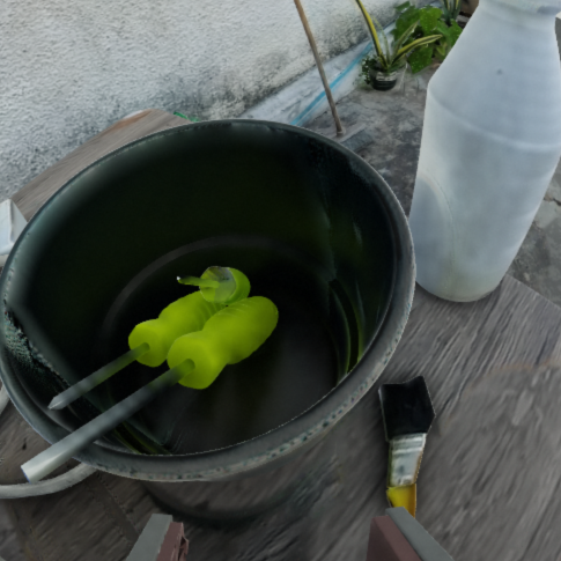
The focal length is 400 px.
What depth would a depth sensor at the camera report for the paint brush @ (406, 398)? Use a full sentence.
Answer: The paint brush @ (406, 398) appears at a camera distance of 0.216 metres.
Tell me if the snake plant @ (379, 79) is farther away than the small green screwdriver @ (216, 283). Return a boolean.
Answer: True
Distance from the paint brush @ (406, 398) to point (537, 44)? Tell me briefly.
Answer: Straight-line distance, point (537, 44) to the paint brush @ (406, 398): 0.196 metres.
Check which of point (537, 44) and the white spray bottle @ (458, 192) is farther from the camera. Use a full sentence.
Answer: Between point (537, 44) and the white spray bottle @ (458, 192), the more distant from the lens is the white spray bottle @ (458, 192).
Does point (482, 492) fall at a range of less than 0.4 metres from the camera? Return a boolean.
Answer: True
